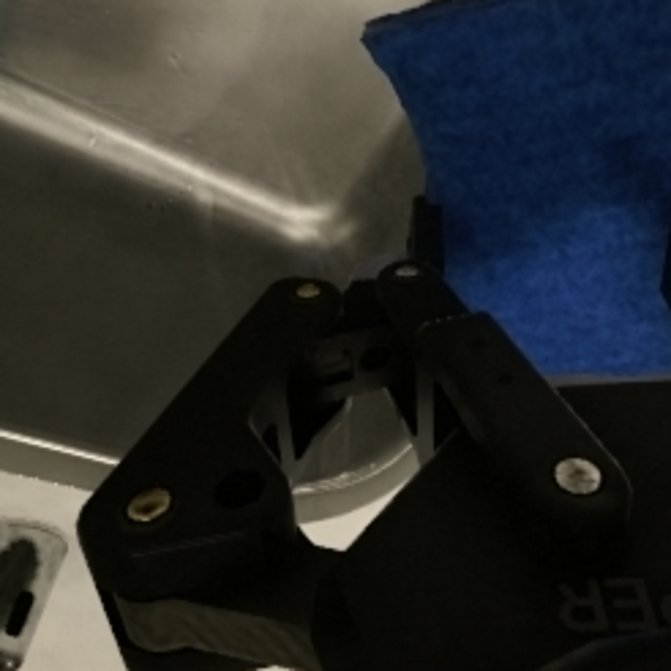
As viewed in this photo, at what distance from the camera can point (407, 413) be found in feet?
0.407

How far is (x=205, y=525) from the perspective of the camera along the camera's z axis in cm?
8.0

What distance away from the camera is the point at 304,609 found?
0.264 ft

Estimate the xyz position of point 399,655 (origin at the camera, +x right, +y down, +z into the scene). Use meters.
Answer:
(0.007, 0.030, 0.068)

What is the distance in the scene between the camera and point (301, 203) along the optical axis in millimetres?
534

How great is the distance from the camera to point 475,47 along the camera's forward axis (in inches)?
5.09

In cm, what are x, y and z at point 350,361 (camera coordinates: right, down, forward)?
(0.4, 0.4, 12.2)

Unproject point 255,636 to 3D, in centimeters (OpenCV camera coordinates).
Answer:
(-0.8, 3.3, 8.3)

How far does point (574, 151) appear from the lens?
0.448 ft

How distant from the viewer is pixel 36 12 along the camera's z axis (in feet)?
1.447

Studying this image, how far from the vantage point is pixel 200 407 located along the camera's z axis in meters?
0.096

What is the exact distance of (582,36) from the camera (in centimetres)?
12.3

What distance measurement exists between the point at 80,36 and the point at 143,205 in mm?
123

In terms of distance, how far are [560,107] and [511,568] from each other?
100 mm
